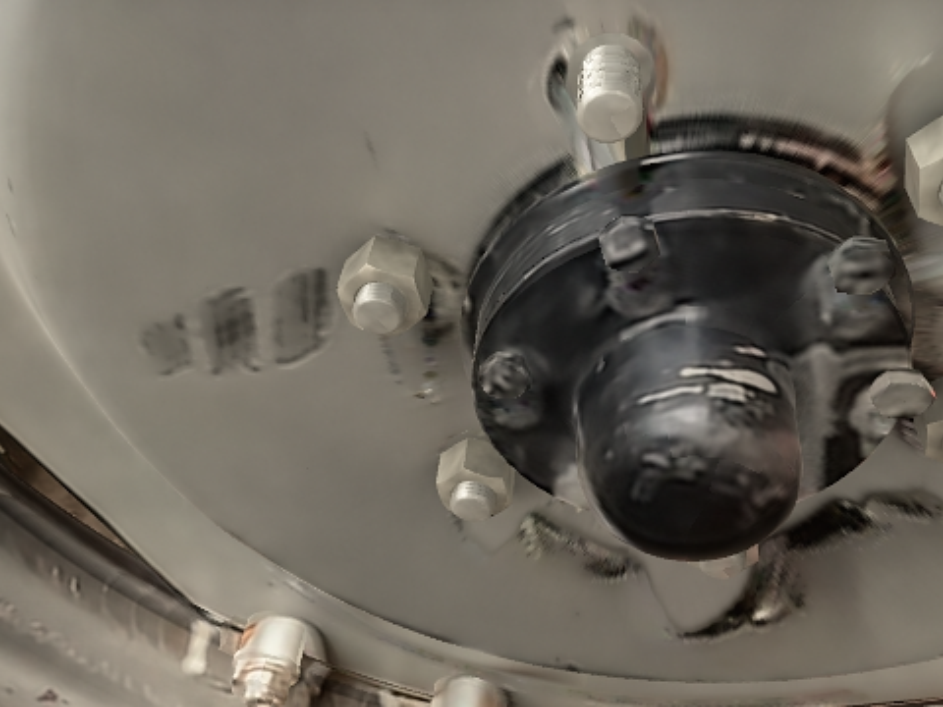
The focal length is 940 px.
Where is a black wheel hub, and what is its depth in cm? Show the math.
Pixel: (604, 385)
Endpoints: (518, 473), (864, 202)
Size in pixels = √((864 − 518)² + (473 − 202)²) = 439 px
Physical size ≈ 10.3 cm
Depth = focal length × physical size / size in pixels = 940 × 10.3 / 439 = 22.1 cm
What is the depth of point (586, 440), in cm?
20.3
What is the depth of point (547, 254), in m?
0.206
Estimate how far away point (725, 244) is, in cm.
19.0
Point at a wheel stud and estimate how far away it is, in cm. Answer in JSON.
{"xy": [617, 110], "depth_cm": 17.7}
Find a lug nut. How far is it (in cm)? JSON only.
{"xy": [411, 270], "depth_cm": 22.0}
